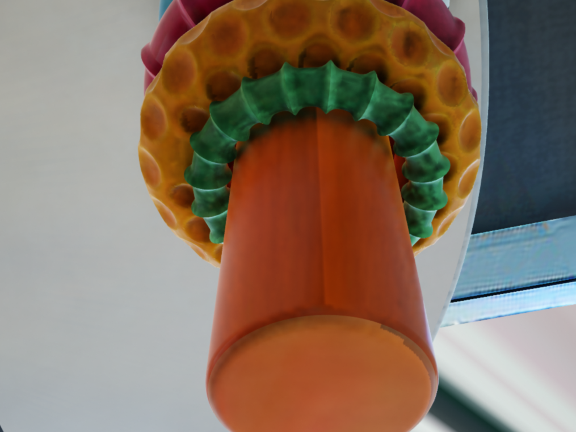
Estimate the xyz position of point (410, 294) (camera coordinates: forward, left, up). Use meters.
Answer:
(0.115, -0.021, -0.013)

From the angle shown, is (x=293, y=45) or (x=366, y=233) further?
(x=293, y=45)

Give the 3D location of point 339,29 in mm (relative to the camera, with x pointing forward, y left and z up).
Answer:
(148, -11, 41)

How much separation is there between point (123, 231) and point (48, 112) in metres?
0.070

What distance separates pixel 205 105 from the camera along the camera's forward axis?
0.515ft

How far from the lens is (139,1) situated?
27.0cm

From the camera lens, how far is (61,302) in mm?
370

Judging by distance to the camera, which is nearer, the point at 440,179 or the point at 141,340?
the point at 440,179

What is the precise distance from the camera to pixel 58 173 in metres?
0.320

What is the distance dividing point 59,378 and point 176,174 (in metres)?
0.285

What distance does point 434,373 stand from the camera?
11.1cm

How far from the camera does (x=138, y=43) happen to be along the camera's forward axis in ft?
0.921

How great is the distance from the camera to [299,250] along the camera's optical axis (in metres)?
0.115

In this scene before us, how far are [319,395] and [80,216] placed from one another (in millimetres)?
248

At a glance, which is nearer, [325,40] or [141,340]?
[325,40]

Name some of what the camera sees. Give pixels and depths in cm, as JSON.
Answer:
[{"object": "green ring", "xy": [422, 194], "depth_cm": 16.1}, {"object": "orange stake", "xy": [310, 348], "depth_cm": 10.6}]

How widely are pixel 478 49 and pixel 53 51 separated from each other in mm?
176

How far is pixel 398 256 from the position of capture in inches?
4.77
